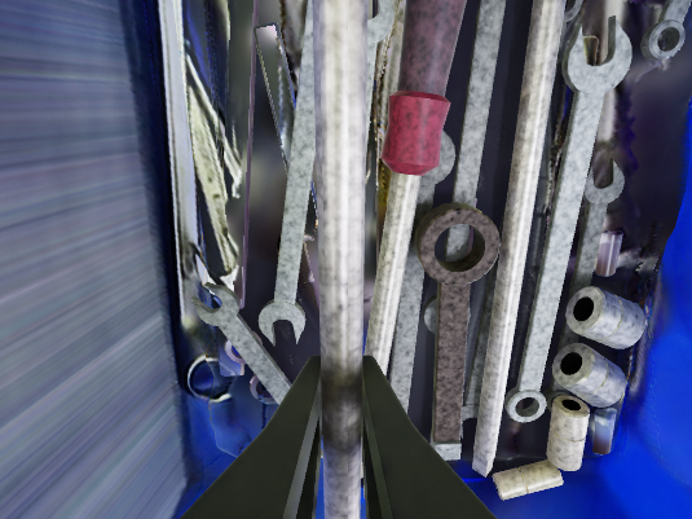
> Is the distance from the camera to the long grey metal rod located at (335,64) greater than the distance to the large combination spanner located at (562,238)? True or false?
False.
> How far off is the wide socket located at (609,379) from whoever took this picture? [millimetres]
Its depth is about 192 mm.
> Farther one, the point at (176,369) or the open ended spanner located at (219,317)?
That's the point at (176,369).
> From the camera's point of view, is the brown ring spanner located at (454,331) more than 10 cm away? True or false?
True.
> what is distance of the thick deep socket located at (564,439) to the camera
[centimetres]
The camera is 21.4 cm from the thick deep socket located at (564,439).
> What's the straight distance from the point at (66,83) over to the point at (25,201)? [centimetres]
Somewhere around 4.6 cm.
